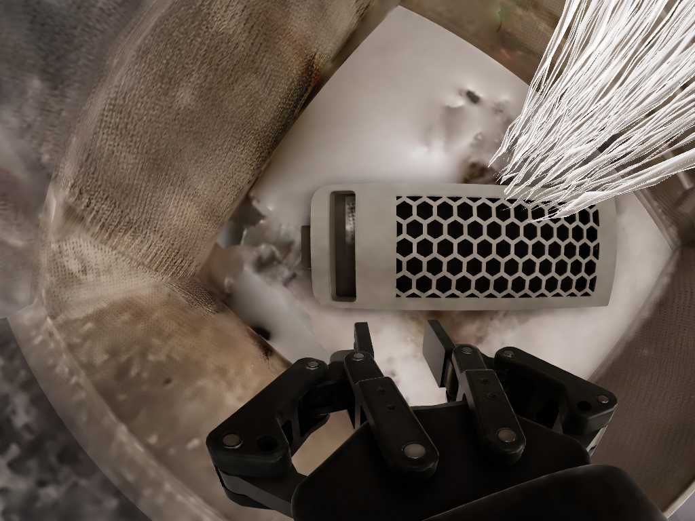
Pixel 592,460 is at a depth of 15 cm.
The distance between the lens and pixel 330,68 is 22 cm.
A straight line from pixel 328,321 to pixel 330,68 would be 22 cm long.
Pixel 345,337 is at a depth of 25 cm.
Between pixel 98,226 and pixel 256,373, the one closer to the camera is pixel 98,226.
Relative to the camera, pixel 480,344 sits at a depth of 23 cm.
